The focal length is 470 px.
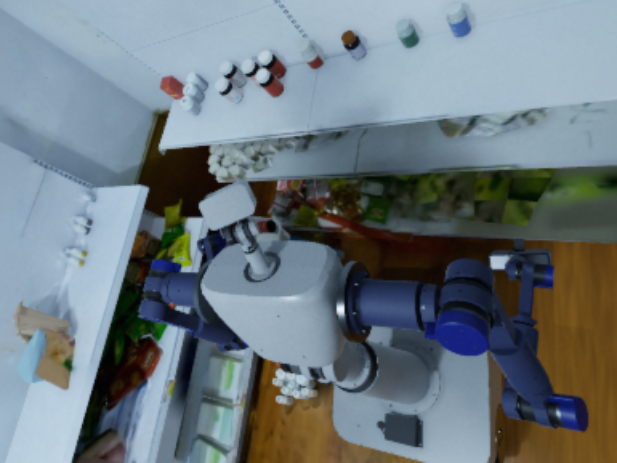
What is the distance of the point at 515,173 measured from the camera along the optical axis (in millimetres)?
2077

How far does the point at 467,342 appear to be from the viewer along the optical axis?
901mm

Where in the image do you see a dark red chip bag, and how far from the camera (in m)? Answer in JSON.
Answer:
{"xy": [141, 362], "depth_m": 1.968}

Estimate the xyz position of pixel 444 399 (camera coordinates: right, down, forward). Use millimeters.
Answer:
(458, 578, 1829)

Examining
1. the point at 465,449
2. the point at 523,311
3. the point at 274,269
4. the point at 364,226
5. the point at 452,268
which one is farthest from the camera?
the point at 364,226

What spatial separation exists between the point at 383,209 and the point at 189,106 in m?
1.045

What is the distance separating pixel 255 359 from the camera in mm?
2558

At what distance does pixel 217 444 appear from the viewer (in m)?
2.337

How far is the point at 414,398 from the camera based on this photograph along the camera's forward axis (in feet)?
5.861

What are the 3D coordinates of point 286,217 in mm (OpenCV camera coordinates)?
(-121, -77, 2505)

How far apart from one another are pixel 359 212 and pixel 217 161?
73.5cm

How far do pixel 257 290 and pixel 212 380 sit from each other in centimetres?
157.8

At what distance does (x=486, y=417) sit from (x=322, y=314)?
3.385ft

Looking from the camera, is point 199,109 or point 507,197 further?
point 507,197

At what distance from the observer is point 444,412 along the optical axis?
1.818m

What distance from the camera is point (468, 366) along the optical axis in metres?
1.826

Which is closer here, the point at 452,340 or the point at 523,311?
the point at 452,340

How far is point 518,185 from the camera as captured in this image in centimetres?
205.4
